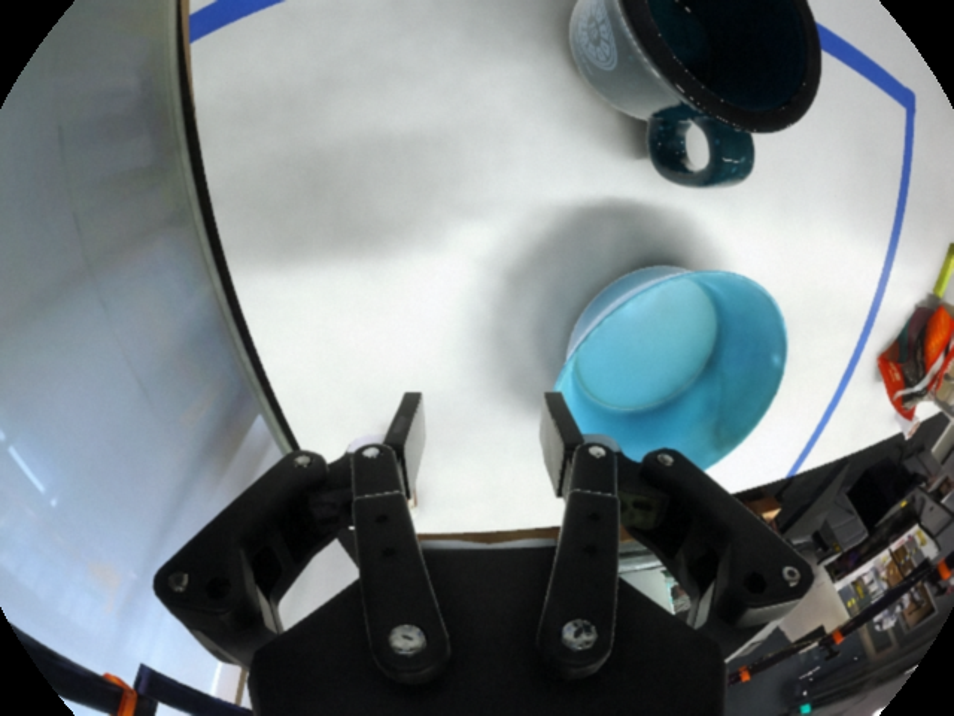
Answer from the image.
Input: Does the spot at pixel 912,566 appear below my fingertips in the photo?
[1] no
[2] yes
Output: 2
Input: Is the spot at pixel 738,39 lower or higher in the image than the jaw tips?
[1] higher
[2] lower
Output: 1
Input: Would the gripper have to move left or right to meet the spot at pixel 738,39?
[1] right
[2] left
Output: 1
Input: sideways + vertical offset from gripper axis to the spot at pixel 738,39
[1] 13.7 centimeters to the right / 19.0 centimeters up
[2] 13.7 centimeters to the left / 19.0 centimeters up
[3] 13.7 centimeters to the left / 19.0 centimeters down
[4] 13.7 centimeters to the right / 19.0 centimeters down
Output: 1
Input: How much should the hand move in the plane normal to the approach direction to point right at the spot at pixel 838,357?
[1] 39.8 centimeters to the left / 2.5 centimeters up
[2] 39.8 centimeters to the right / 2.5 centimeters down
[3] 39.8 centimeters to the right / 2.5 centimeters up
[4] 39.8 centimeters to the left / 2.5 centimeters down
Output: 2
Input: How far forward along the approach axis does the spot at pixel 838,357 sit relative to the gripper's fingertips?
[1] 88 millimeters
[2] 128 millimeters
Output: 2
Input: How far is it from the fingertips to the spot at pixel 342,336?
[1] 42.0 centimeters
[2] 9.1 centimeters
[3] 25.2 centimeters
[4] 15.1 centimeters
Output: 4
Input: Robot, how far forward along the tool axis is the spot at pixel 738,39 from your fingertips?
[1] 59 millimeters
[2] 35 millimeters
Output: 2
